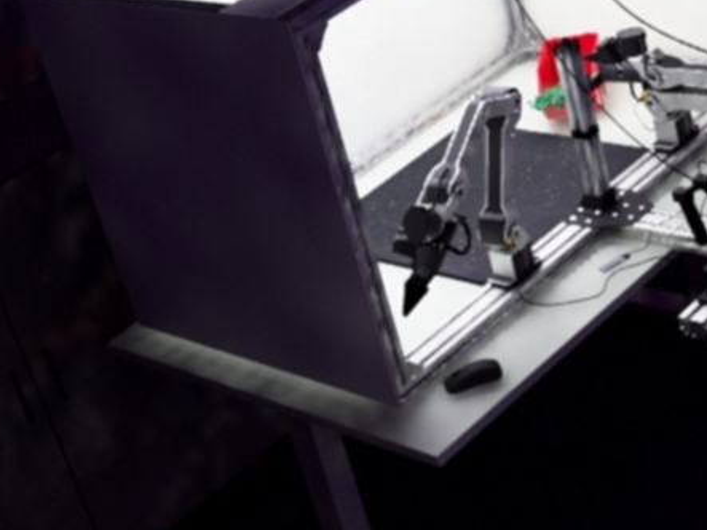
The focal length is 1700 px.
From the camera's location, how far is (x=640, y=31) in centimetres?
373.5

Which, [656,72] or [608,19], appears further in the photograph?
[608,19]

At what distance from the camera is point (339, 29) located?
13.430ft

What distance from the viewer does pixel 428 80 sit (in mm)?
4350

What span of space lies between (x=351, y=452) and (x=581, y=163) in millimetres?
1248

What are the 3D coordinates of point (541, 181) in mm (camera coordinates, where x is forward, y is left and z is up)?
(3895, -430, 191)

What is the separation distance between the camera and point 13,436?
3.944 metres

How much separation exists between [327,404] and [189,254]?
1.456ft

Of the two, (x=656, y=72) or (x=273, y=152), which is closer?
(x=273, y=152)

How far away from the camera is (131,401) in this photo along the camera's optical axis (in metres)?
4.173

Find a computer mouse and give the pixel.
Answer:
(477, 375)

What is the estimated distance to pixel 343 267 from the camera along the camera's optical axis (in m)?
3.142

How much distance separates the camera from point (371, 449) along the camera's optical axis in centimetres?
449.3

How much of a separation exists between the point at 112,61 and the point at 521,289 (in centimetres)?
93.6

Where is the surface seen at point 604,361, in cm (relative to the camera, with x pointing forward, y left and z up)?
(457.3, -67.2, -25.9)

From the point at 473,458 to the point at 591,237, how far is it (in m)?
0.936

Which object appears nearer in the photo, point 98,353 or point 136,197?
point 136,197

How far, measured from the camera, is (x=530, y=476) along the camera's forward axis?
4.219 meters
